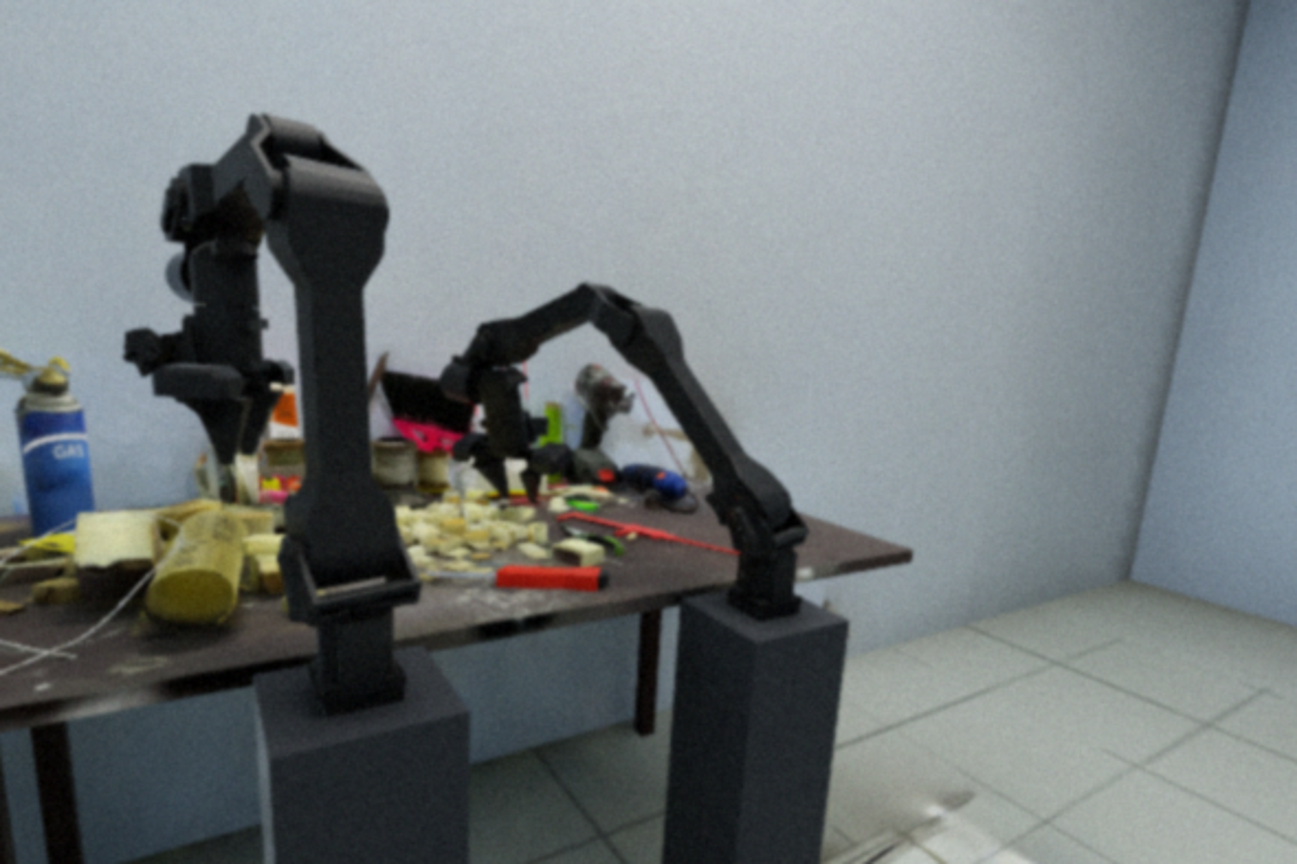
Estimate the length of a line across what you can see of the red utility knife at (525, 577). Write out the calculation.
Actual size ≈ 20.9 cm
Endpoints: (429, 575), (608, 579)
Size in pixels = √((608 - 429)² + (579 - 575)²) = 179 px
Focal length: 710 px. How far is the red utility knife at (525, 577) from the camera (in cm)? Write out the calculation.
Distance from the camera = focal length × actual size / size in pixels = 710 × 20.9 / 179 = 82.9 cm
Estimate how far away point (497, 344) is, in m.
0.980
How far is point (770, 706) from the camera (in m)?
0.767
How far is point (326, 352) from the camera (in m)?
0.526
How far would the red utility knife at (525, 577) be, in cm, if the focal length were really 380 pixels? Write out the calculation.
Distance from the camera = focal length × actual size / size in pixels = 380 × 20.9 / 179 = 44.4 cm
